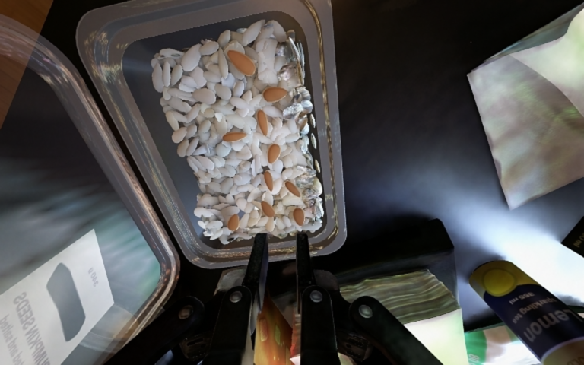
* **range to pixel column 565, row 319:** 19 cm
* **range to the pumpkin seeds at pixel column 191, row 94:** 14 cm
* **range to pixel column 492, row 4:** 15 cm
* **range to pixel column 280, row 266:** 26 cm
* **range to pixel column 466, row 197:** 22 cm
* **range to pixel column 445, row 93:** 17 cm
